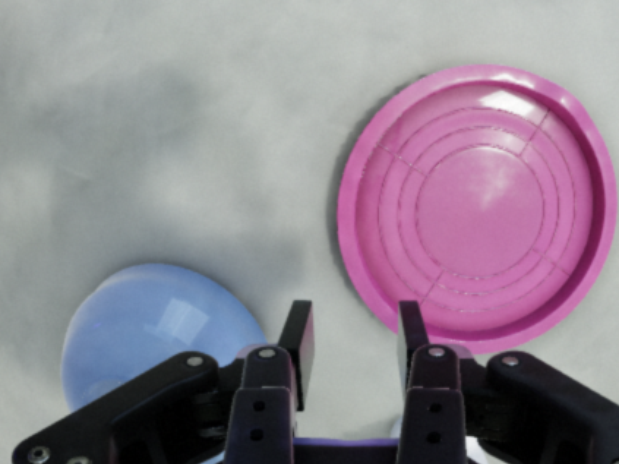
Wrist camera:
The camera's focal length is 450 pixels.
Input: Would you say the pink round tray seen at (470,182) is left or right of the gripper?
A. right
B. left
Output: A.
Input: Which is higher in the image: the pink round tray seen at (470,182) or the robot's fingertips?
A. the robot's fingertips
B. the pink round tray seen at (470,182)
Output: B.
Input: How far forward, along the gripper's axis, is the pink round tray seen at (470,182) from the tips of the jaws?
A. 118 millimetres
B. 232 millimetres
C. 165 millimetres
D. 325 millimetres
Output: A.
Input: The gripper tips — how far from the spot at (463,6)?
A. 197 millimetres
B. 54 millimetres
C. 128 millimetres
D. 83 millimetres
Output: A.
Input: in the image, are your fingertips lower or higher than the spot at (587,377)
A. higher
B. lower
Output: A.
